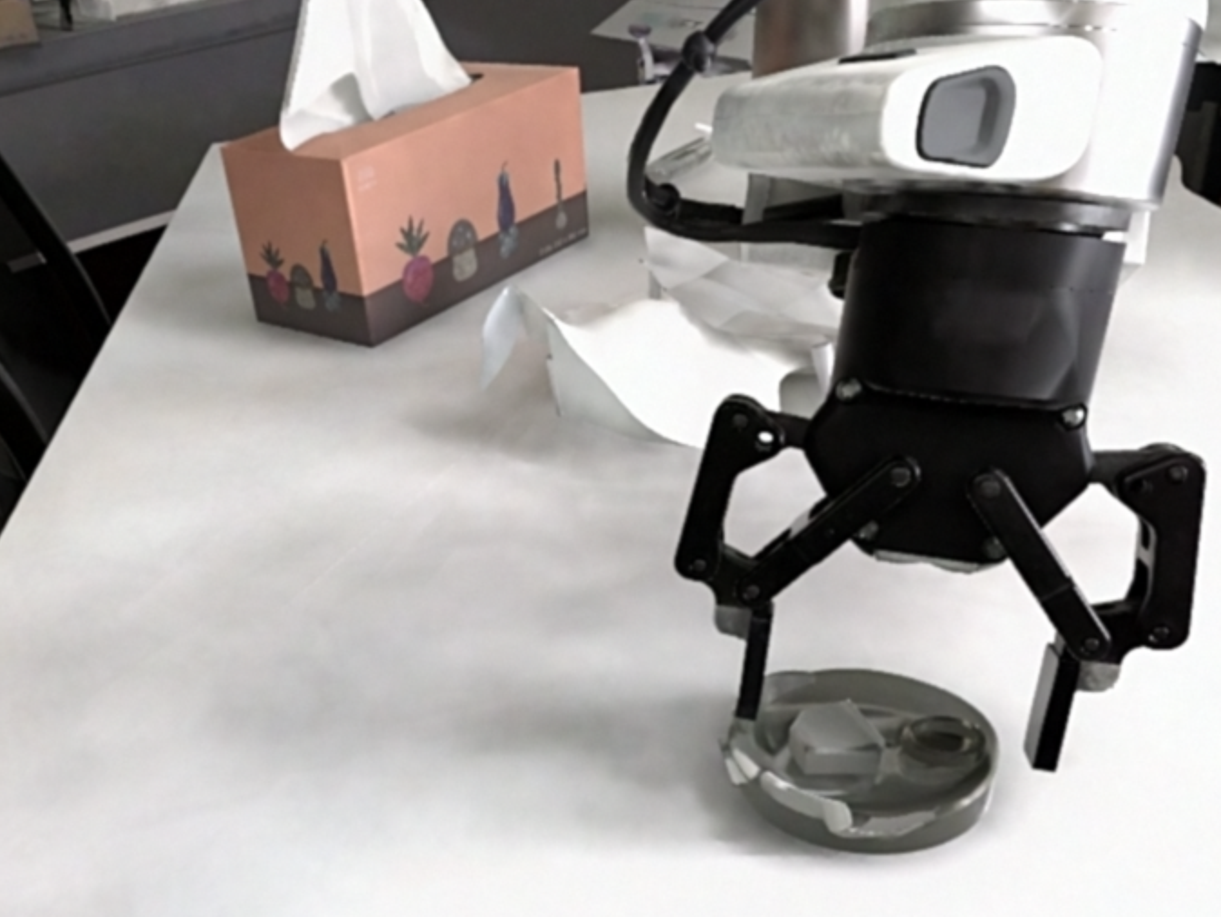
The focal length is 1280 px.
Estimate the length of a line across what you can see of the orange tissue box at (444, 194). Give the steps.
True size ≈ 26.1 cm
Endpoints: (244, 265), (582, 146)
Size in the image = √((582 − 244)² + (265 − 146)²) = 358 px
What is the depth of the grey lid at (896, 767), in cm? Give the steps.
True size ≈ 8.6 cm
Endpoints: (728, 734), (992, 787)
Size in the image = √((992 − 728)² + (787 − 734)²) = 269 px
Depth = focal length × true size ÷ size in the image = 1280 × 8.6 ÷ 269 = 40.9 cm
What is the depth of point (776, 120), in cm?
32.9
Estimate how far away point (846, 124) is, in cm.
31.1
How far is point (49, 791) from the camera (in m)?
0.493
